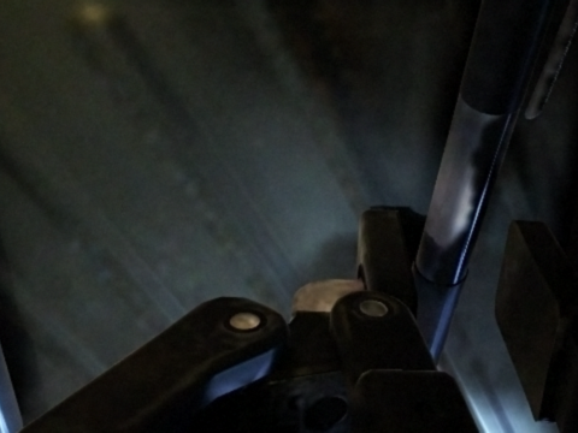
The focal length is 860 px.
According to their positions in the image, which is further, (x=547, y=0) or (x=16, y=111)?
(x=16, y=111)

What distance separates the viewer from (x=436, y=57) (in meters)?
0.144

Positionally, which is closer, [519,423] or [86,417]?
[86,417]

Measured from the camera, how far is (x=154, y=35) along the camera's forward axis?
0.141 metres

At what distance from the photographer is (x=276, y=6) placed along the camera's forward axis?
13.6 centimetres

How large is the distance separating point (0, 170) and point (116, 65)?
3.6 centimetres

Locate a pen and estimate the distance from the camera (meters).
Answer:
(475,146), 0.143 meters

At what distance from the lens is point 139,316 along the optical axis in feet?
0.641

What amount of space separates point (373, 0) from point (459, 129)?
26 millimetres

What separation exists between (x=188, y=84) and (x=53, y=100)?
0.080 ft

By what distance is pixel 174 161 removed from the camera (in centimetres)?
16.0

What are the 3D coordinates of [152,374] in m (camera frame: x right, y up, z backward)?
(-0.017, -0.019, -0.105)

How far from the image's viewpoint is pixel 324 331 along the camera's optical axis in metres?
0.128

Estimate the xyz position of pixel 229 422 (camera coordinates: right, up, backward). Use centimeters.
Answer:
(-0.8, -2.8, -11.9)

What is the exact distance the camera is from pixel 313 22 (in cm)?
13.9

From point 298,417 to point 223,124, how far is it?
0.058m

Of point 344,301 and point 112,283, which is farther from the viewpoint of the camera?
point 112,283

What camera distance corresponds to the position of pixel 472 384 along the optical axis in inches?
8.31
